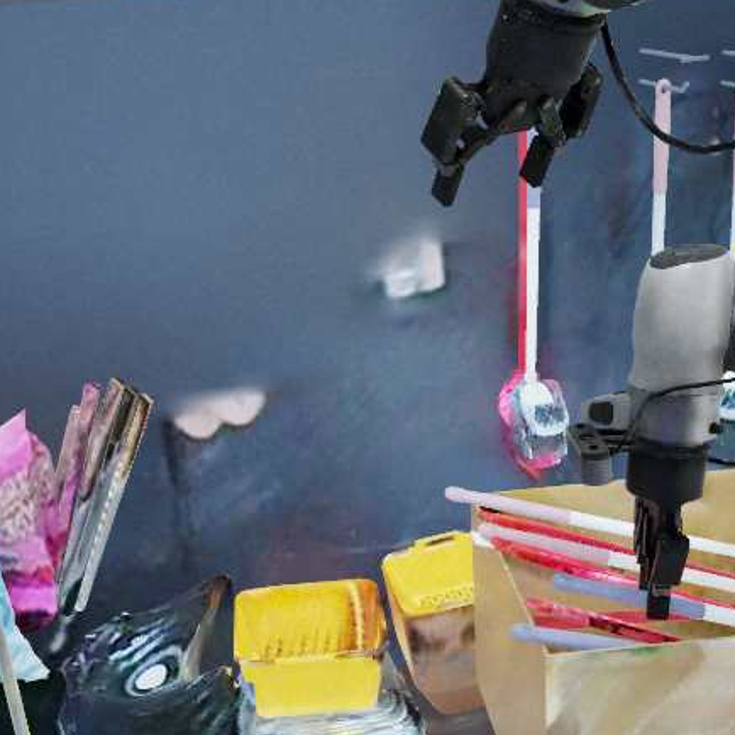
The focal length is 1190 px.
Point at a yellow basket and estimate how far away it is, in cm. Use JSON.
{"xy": [331, 657], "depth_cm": 162.3}
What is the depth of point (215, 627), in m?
1.866
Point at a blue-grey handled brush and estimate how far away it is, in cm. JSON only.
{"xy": [727, 617], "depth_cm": 120.1}
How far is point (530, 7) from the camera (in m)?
0.832
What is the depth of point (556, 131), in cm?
93.3
